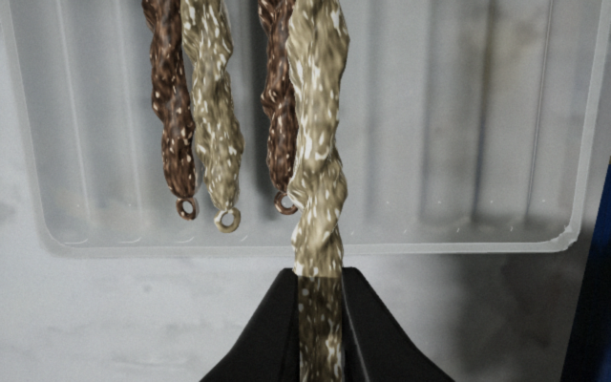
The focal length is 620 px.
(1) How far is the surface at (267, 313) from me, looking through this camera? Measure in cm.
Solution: Around 9 cm.
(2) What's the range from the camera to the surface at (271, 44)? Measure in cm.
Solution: Around 15 cm.
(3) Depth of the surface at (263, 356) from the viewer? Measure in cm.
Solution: Around 8 cm.
